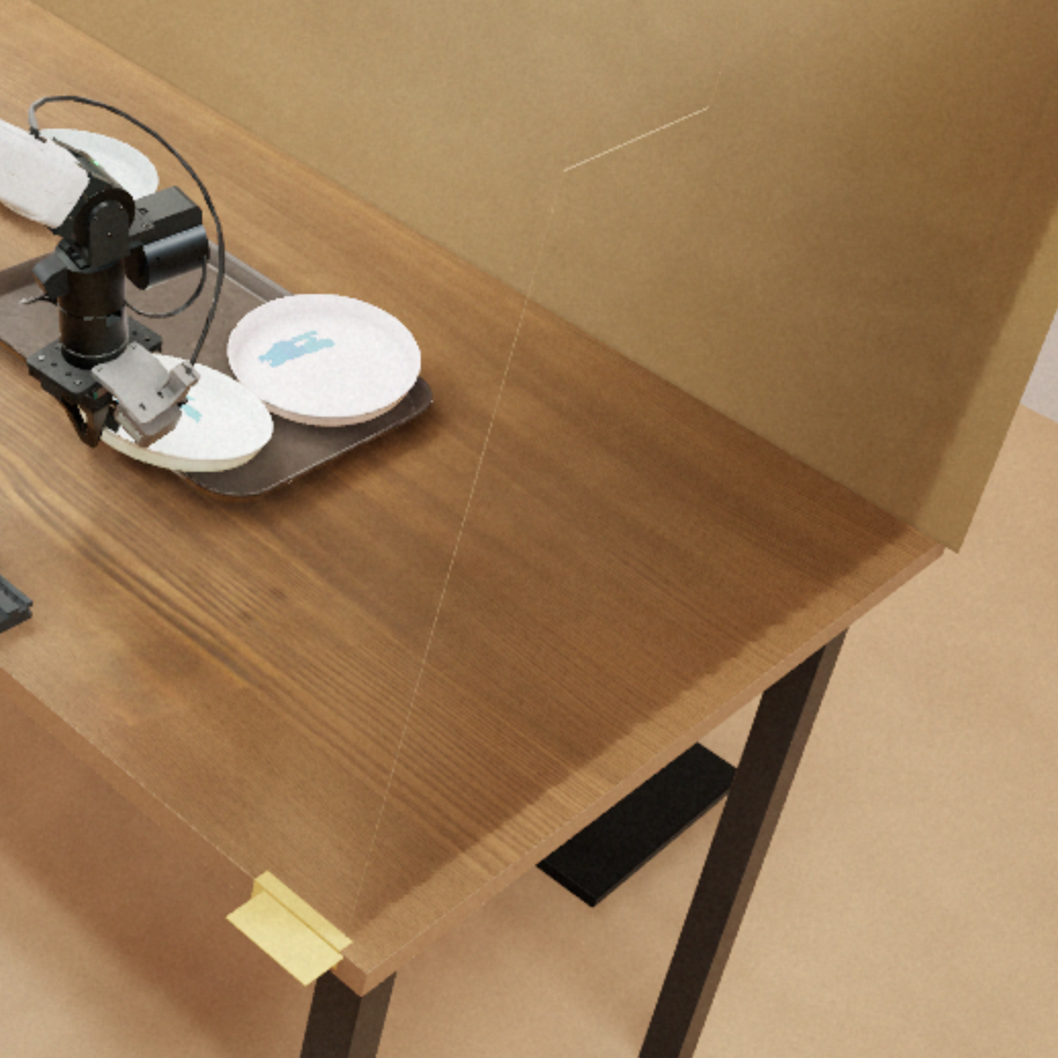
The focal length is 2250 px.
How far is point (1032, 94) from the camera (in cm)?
188.8
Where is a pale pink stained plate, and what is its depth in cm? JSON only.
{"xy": [297, 364], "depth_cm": 215.6}
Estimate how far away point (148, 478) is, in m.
2.00
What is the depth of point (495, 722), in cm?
179.9
